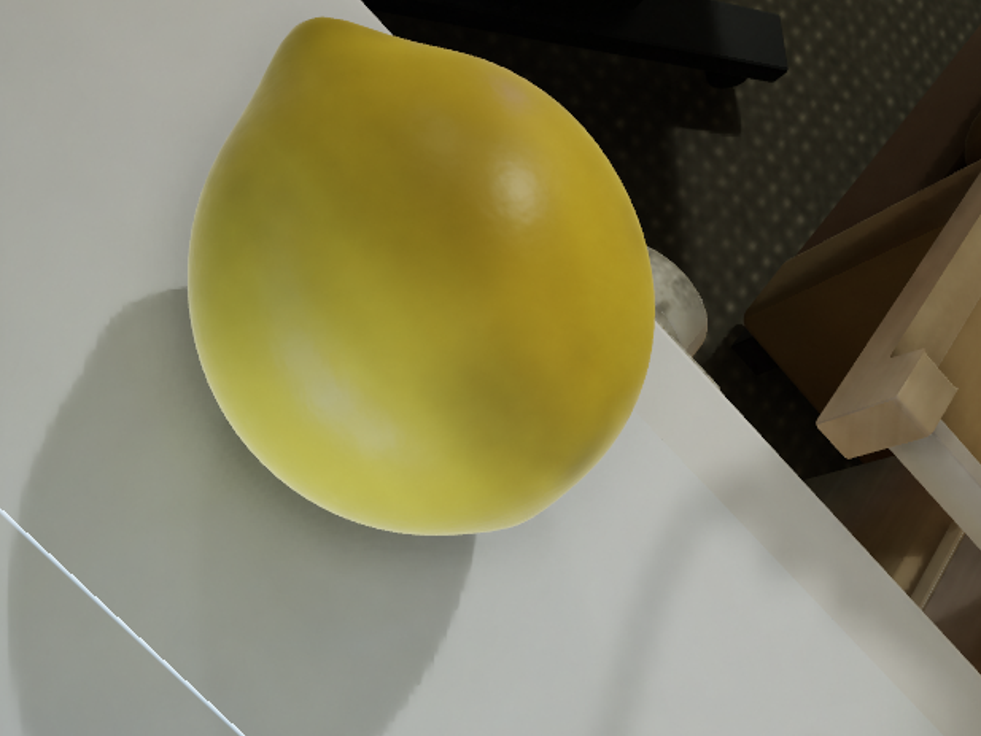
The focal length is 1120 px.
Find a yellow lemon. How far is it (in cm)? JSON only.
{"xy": [447, 336], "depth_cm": 13.3}
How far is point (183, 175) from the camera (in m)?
0.184
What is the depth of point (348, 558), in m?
0.186
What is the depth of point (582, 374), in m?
0.143
